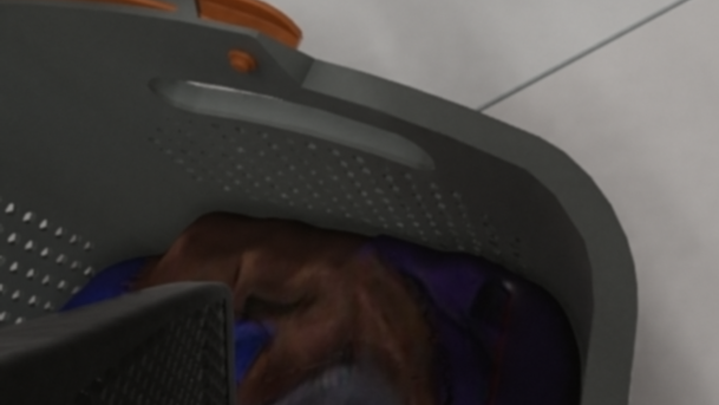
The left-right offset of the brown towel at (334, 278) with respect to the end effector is 5.6 cm left.
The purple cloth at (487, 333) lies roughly 19.9 cm from the fingertips.
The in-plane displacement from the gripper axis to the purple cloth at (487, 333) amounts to 0.7 cm right and 7.3 cm down.
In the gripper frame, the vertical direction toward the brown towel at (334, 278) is down.
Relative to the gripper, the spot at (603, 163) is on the right.
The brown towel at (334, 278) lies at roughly 30.0 cm from the camera.
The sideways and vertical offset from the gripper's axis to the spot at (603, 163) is 7.3 cm right and 1.8 cm down.
